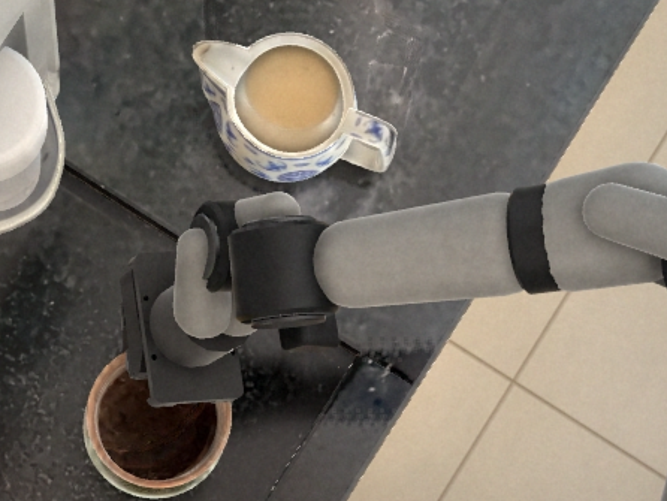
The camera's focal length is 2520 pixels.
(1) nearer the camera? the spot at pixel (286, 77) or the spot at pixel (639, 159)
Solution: Should be the spot at pixel (286, 77).
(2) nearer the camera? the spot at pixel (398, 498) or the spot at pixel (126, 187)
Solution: Should be the spot at pixel (126, 187).
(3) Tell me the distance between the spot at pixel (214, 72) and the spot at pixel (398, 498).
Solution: They're about 1.06 m apart.
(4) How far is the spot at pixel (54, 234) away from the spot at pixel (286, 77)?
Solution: Roughly 0.21 m.
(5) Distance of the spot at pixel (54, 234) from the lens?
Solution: Its depth is about 1.90 m.
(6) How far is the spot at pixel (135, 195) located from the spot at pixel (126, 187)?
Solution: Close to 0.01 m.
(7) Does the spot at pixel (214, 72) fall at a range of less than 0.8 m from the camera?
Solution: Nope.
